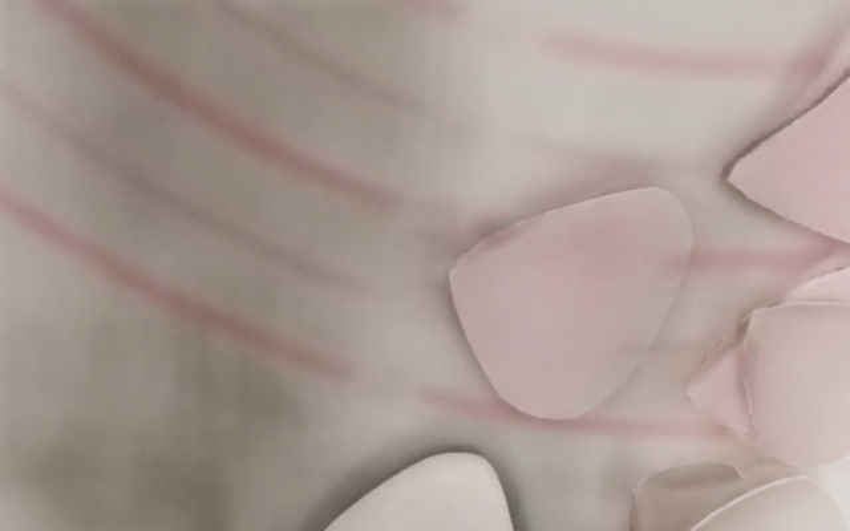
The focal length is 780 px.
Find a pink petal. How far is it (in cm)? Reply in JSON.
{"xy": [538, 337], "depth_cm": 10.4}
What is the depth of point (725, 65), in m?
0.095
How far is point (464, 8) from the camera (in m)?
0.093
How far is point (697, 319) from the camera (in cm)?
10.5
